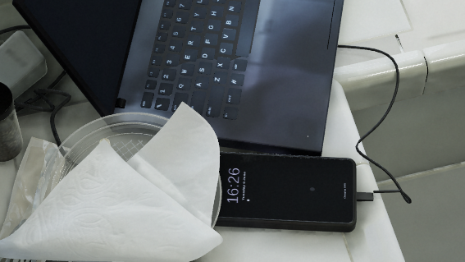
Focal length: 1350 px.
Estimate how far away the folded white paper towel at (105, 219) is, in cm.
135.0
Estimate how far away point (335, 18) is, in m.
1.500
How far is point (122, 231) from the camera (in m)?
1.321
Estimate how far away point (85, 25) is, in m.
1.386
